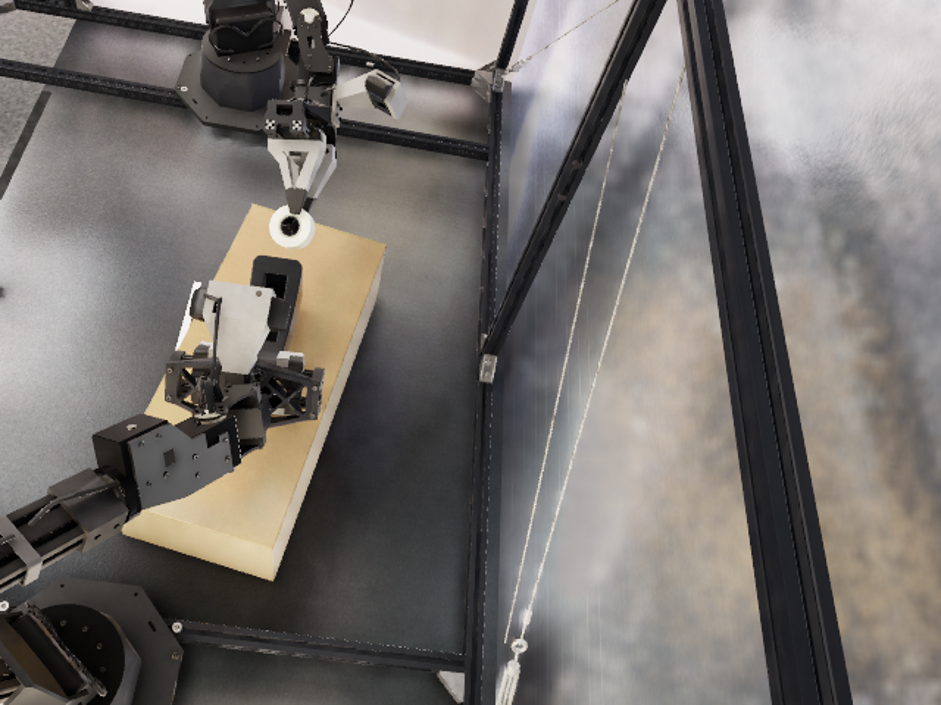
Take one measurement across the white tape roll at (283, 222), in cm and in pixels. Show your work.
Physical size ≈ 5.4 cm
Edge pixels: (269, 223), (314, 232)
Apparent size = √((314 - 269)² + (232 - 223)²) = 46 px
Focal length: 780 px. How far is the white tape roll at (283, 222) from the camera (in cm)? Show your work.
Distance from the camera = focal length × physical size / apparent size = 780 × 5.4 / 46 = 91.6 cm
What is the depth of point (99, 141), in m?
1.204
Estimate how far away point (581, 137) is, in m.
0.716
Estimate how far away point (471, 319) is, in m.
1.138
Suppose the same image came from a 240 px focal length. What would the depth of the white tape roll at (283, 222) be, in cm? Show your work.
Distance from the camera = focal length × physical size / apparent size = 240 × 5.4 / 46 = 28.2 cm
